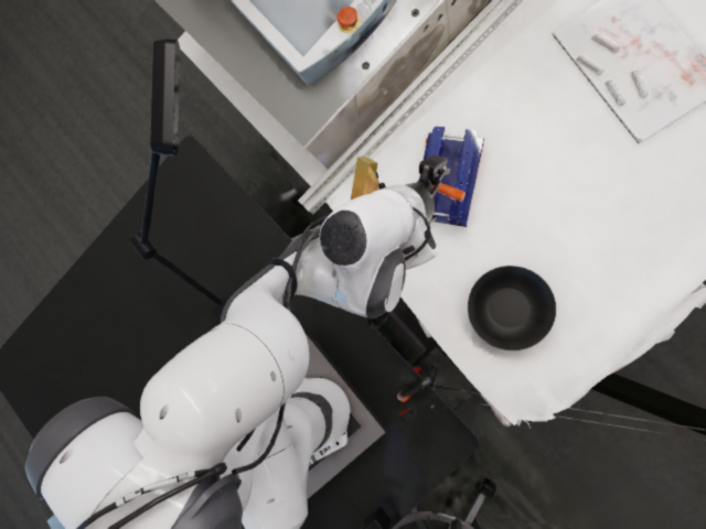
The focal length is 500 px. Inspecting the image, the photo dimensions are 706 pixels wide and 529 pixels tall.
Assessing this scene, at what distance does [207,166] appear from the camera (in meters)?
1.28

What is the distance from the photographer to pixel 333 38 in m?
0.93

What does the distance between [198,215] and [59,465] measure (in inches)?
35.55

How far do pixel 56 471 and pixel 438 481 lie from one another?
83.3cm

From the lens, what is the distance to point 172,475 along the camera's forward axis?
0.44 m

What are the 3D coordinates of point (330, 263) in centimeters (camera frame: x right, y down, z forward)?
(-3.2, -0.1, 70.5)

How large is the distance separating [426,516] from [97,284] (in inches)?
47.53

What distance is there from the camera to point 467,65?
44.11 inches

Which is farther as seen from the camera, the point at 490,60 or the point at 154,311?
the point at 154,311

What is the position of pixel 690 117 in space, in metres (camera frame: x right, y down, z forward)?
(0.680, -0.297, 1.000)

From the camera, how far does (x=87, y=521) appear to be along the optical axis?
40.5 centimetres

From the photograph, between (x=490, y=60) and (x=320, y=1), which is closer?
(x=320, y=1)

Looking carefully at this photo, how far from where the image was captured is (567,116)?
41.64 inches

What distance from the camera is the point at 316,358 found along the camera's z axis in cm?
111.9

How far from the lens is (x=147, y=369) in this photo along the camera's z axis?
1.28 metres

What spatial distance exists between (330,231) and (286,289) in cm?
10.8

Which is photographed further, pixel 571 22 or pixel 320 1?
pixel 571 22
